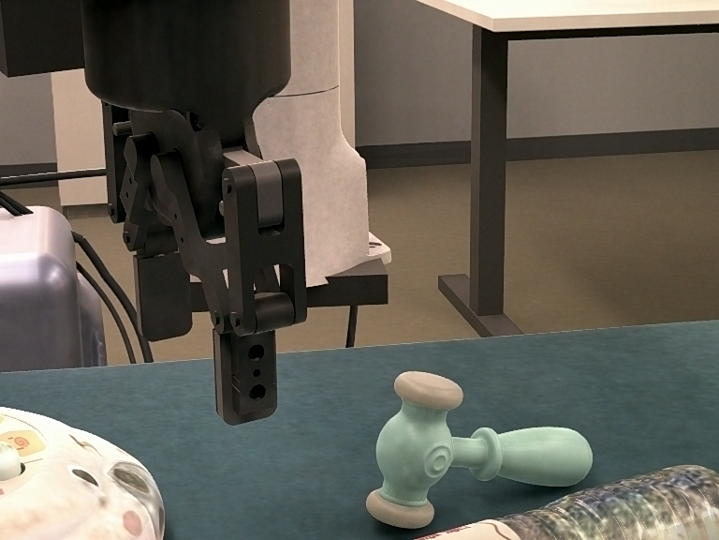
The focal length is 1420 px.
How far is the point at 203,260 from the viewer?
1.648 feet

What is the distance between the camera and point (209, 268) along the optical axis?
50.2cm

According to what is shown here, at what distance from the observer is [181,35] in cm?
47.6

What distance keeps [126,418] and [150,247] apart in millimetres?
290

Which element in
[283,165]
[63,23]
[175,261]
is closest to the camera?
[63,23]

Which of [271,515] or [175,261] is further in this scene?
[271,515]

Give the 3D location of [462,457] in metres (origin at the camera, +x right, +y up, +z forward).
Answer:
(0.051, -0.093, 0.709)

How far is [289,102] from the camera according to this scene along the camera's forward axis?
1018 mm

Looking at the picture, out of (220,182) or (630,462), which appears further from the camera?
(630,462)

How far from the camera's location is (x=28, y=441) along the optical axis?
27.15 inches

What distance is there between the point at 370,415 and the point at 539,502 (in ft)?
0.483

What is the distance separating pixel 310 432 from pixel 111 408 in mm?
129

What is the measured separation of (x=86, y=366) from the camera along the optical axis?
3.825 feet

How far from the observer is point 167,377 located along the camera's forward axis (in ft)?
2.998

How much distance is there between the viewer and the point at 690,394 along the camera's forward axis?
0.875 meters

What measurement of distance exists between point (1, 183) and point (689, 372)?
597mm

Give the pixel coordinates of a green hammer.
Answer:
(415,435)

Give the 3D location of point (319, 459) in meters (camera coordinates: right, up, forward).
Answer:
(-0.022, -0.105, 0.788)
